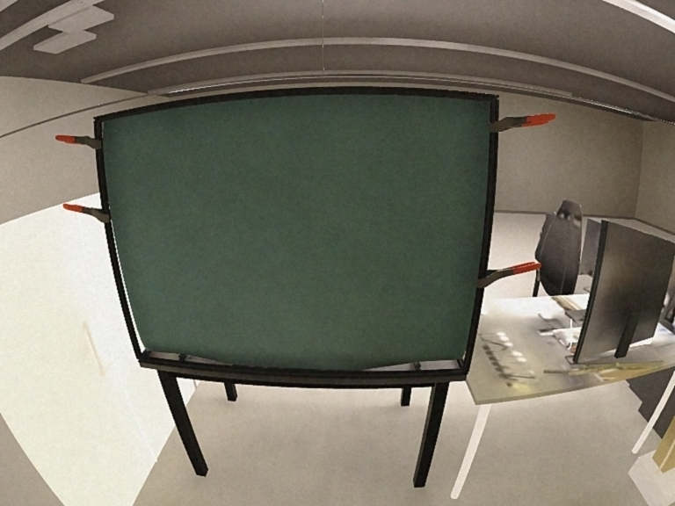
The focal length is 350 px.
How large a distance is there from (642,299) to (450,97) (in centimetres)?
119.1

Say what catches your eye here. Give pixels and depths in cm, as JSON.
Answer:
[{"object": "monitor", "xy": [625, 286], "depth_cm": 106.4}]

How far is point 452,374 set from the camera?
3.610 ft

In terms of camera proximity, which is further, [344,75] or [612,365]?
[344,75]

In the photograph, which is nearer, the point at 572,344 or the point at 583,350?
the point at 583,350

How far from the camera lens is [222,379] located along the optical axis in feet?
3.958

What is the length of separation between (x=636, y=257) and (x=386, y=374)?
109.2 cm

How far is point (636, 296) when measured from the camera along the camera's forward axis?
1.079 metres

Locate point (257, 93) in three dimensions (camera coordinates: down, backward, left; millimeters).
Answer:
(-423, -850, 211)

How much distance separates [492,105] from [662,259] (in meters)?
1.074

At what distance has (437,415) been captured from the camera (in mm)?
1215

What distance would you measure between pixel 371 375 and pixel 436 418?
376 millimetres

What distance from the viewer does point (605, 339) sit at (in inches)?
44.18

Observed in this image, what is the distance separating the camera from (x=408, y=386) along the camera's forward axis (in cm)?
118.5

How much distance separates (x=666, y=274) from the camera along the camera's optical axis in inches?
41.79

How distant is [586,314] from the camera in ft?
3.558

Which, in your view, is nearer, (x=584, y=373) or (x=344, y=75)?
(x=584, y=373)

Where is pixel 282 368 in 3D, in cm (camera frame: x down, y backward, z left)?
(40.3, -117.2, 19.2)
